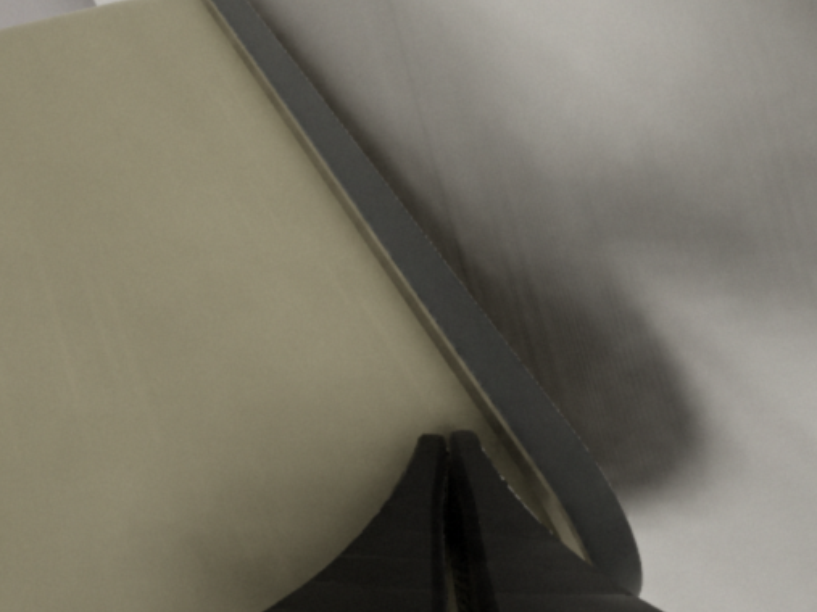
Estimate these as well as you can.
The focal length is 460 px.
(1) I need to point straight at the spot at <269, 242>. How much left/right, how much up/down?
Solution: 5.8 centimetres to the left, then 5.0 centimetres up
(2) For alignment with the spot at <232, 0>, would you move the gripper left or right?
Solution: left
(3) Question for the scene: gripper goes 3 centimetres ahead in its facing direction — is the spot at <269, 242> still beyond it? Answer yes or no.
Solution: yes
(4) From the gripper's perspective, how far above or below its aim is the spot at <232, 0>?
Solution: 15.3 centimetres up
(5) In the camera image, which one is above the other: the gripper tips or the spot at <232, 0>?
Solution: the spot at <232, 0>
